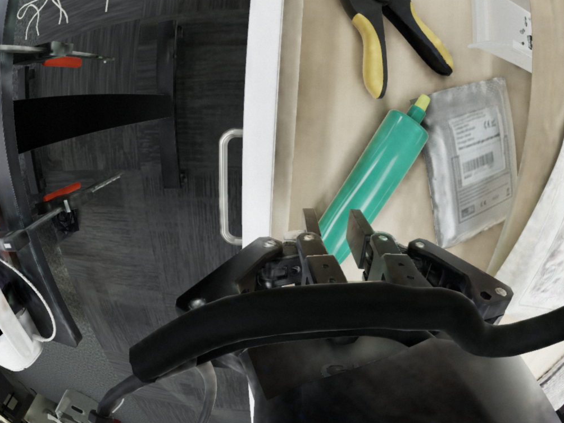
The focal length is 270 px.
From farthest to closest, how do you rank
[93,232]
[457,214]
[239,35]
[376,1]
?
1. [93,232]
2. [239,35]
3. [457,214]
4. [376,1]

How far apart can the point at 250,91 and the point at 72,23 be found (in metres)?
1.29

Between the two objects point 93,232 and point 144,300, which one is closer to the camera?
point 93,232

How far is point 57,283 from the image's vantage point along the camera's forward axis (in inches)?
46.92

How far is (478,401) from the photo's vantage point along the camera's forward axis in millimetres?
25

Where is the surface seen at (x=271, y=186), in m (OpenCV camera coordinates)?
(-0.006, -0.015, 0.159)

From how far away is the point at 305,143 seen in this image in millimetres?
249

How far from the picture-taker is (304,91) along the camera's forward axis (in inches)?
9.06

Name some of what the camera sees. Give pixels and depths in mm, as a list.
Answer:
- spring clamp (431, 45): 181 mm

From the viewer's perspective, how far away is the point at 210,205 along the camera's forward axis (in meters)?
1.03

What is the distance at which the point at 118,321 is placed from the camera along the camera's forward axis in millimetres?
1280

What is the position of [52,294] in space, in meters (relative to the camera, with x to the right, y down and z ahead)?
(-0.289, 0.104, 0.240)

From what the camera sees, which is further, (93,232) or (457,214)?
(93,232)

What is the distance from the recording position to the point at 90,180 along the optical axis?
97.2 centimetres

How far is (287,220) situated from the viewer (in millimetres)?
192

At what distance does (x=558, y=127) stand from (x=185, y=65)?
1012 mm

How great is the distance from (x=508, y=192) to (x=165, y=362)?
0.38 meters

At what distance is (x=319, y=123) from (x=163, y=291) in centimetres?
122.3
